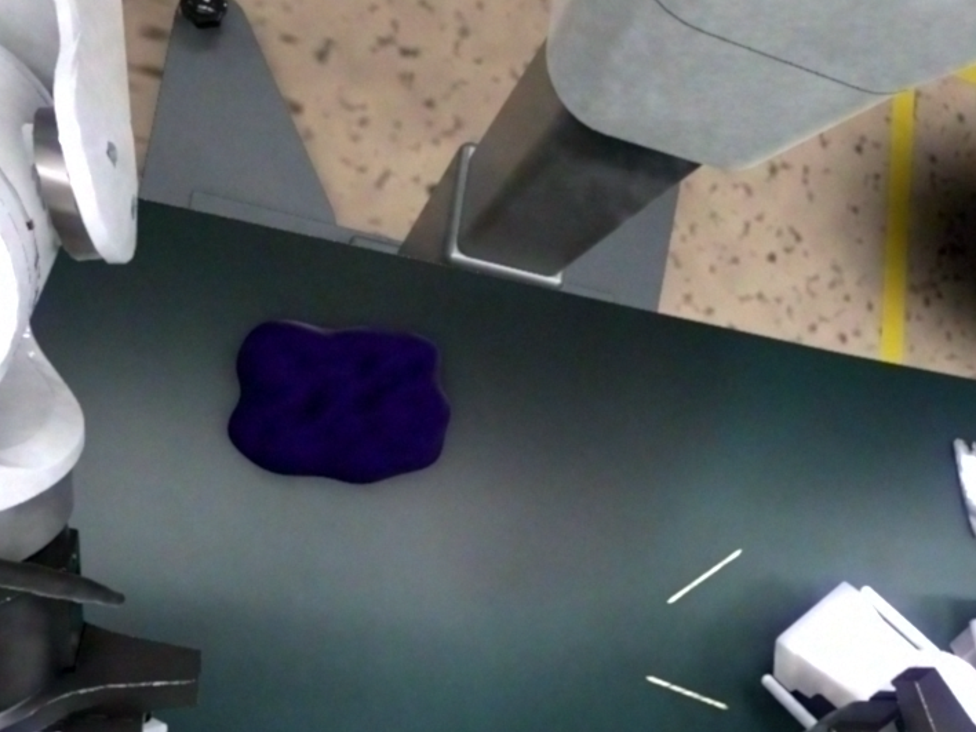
Camera distance of the purple cloth?
603mm
Determine whether the purple cloth is wider than 200mm.
no
